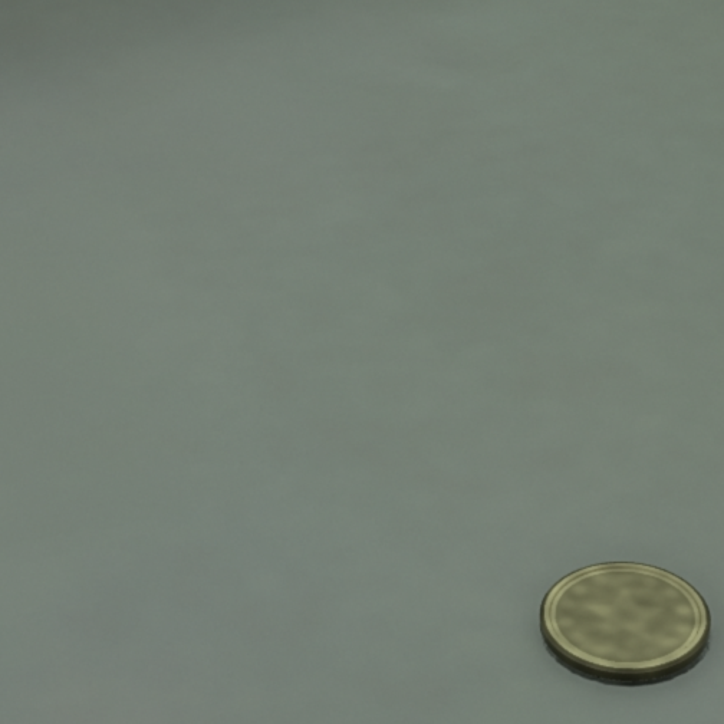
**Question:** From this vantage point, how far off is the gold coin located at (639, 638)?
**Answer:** About 12.3 in.

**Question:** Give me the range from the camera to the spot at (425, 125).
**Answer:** Looks like 17.1 in.

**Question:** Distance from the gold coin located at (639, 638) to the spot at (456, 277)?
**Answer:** 3.7 in or so.

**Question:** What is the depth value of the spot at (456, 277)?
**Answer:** 15.4 in.

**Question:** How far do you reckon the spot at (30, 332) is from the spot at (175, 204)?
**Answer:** 1.7 in

